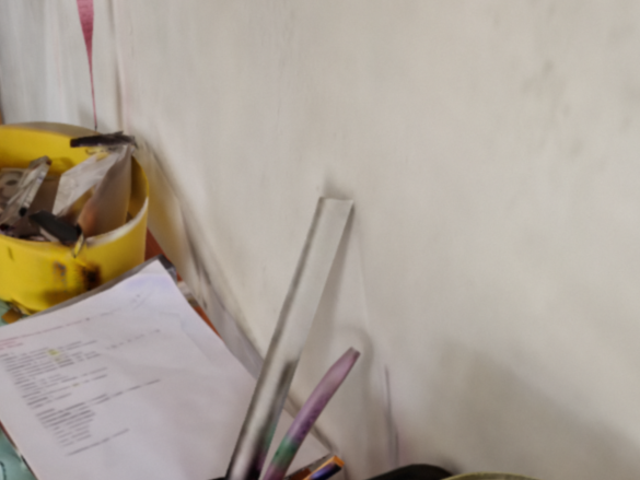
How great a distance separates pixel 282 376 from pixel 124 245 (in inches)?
14.42

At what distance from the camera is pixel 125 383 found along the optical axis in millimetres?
703

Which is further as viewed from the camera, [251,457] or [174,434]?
[174,434]

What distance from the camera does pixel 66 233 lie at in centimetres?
84.6

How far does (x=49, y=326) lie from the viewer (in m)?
0.760

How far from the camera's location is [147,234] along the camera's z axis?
1.019 meters

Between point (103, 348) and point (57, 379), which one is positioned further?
point (103, 348)

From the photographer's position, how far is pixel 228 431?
0.666 meters

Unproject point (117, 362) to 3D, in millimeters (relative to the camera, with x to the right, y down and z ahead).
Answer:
(-192, 116, 729)

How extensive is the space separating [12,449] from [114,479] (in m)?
0.138

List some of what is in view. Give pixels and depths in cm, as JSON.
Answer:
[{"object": "yellow basin", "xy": [73, 259], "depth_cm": 81.1}, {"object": "white printed paper", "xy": [120, 458], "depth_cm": 62.6}, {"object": "purple pen", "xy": [323, 397], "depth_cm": 54.1}]

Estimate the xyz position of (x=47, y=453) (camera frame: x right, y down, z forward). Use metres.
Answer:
(-0.221, 0.173, 0.622)

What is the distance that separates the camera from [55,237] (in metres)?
0.837

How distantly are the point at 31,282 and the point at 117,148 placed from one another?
0.251 meters

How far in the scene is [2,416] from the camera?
64.8 centimetres

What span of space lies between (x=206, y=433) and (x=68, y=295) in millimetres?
270

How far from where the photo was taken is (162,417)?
67.2 cm
